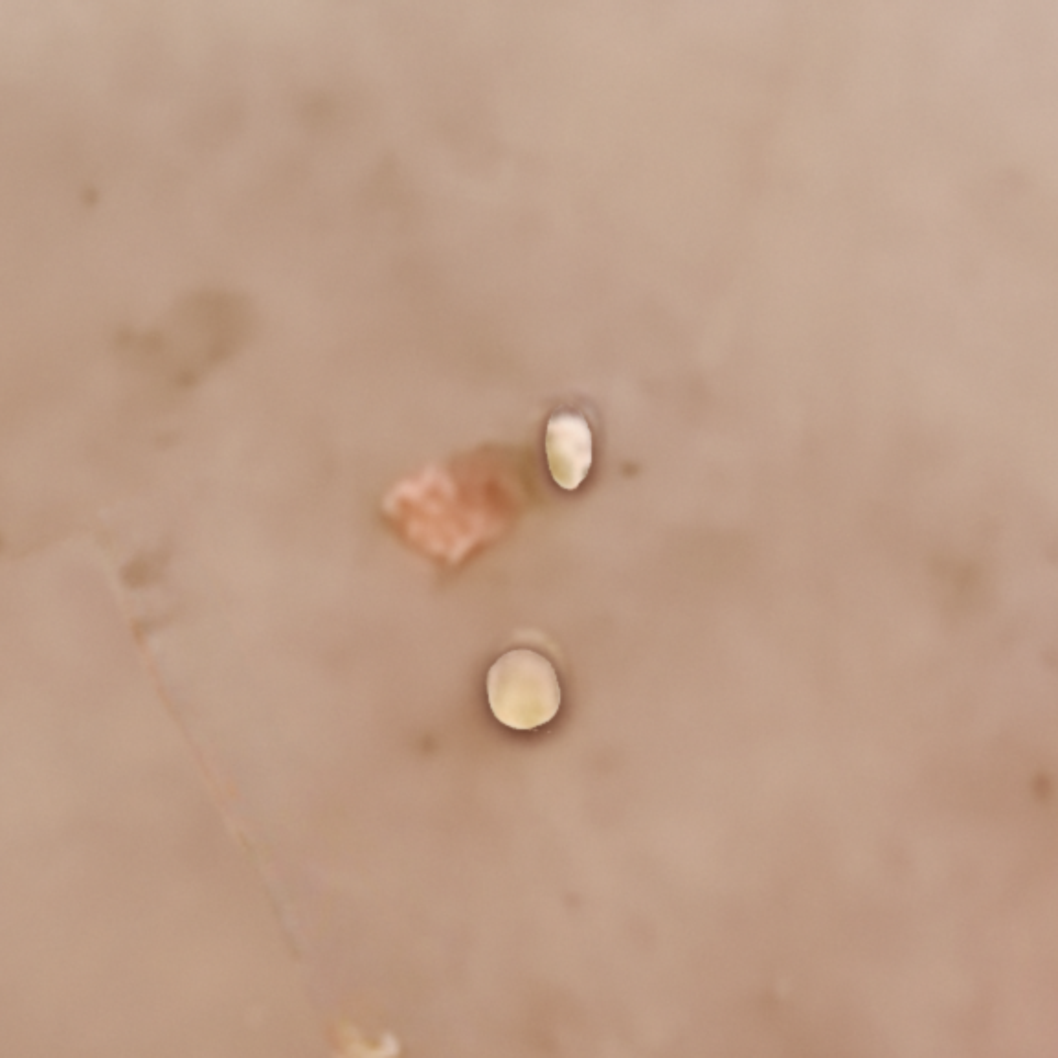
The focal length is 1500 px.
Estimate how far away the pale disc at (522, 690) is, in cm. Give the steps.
Actual size ≈ 4.0 cm
Edges: (510, 652), (535, 727)
Size in the image = √((535 - 510)² + (727 - 652)²) = 79 px
Distance = focal length · actual size / size in the image = 1500 · 4.0 / 79 = 75.9 cm
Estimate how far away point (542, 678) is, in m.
0.72
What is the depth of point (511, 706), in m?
0.71
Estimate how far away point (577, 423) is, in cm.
78.3
